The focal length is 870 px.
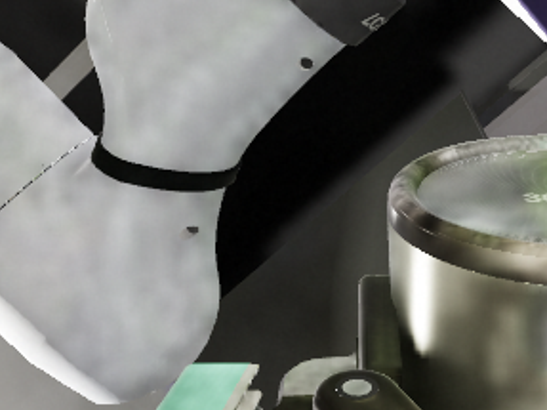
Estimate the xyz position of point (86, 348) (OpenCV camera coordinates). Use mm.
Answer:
(-93, 72, 449)

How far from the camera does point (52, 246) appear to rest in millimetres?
435

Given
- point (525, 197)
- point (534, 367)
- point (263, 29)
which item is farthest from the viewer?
point (263, 29)

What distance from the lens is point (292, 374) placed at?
134 millimetres

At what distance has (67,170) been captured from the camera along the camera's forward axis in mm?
447

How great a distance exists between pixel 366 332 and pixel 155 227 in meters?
0.304

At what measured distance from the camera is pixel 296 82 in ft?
1.397

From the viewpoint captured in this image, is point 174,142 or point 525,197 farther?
point 174,142

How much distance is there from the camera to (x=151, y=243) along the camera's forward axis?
17.16 inches

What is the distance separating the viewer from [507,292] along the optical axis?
12.0 cm

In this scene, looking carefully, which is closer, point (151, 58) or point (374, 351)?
point (374, 351)

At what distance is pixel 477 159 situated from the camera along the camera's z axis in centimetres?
16.2

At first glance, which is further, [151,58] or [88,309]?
[88,309]

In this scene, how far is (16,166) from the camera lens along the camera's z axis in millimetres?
439

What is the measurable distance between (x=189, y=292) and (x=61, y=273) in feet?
0.214

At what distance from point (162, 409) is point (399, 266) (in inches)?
1.85

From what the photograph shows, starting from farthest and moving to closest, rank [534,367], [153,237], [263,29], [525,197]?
1. [153,237]
2. [263,29]
3. [525,197]
4. [534,367]

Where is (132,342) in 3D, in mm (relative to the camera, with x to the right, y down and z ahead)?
(-71, 69, 449)

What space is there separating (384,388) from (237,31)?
292 millimetres

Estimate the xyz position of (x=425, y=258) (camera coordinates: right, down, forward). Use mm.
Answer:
(23, 8, 130)

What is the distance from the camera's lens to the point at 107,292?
439mm

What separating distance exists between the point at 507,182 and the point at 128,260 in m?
0.307

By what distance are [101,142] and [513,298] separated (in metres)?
0.329
